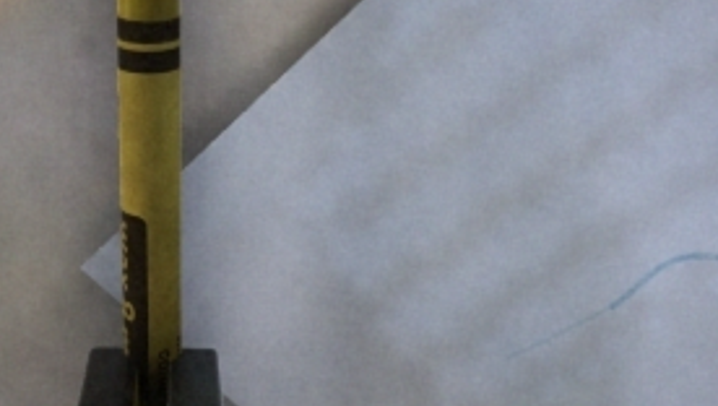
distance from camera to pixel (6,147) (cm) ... 18.5
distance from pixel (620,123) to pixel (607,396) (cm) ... 4.9
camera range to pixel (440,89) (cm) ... 19.0
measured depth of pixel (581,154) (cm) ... 19.8
